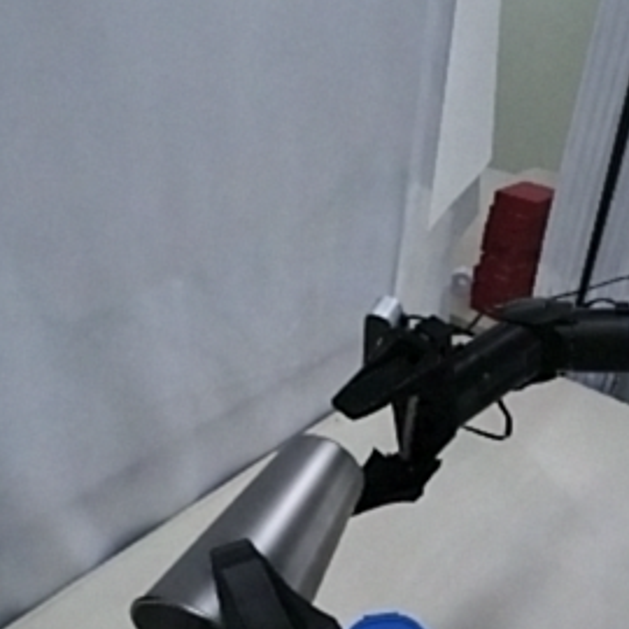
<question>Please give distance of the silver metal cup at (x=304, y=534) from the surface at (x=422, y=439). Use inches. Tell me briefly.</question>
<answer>Approximately 6.4 in.</answer>
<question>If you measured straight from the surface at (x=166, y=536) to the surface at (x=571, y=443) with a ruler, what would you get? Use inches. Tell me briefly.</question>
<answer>Somewhere around 27.6 in.</answer>
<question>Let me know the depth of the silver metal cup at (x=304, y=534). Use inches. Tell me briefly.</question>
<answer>Roughly 12.5 in.</answer>
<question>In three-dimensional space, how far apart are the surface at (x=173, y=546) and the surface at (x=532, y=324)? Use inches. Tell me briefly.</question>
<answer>It comes to 23.5 in.</answer>
